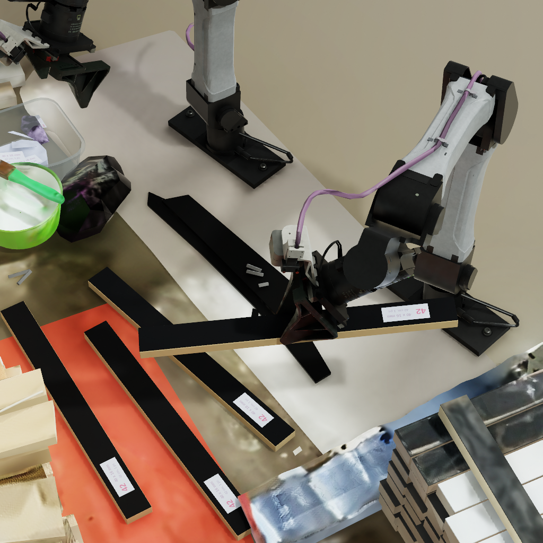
1. I want to know how far the green handled brush seen at column 9, row 169 is from the camera.
2.46 meters.
2. please estimate depth for the dark grey slat seen at column 479, row 445
1.94 meters.
3. Identify whichever of the black wooden slat seen at column 265, row 326 and the black edging strip seen at column 217, row 238 lies farther from the camera.
The black edging strip.
4. Please give distance of the dark grey slat seen at column 479, row 445 from the black edging strip seen at column 217, row 238.
0.68 meters.
5. Compute the norm of the vector from the black wooden slat seen at column 265, row 326 to the green handled brush seen at column 9, row 169.
0.63 meters.
6. Guess how far point column 27, row 533 is from the lens.
1.83 meters.
7. Tell me if point column 324, row 368 is nearer to the camera than 4 meters.
Yes.
8. Roughly how far is point column 35, row 377 from point column 502, row 522 in the actual scene?
0.60 meters.
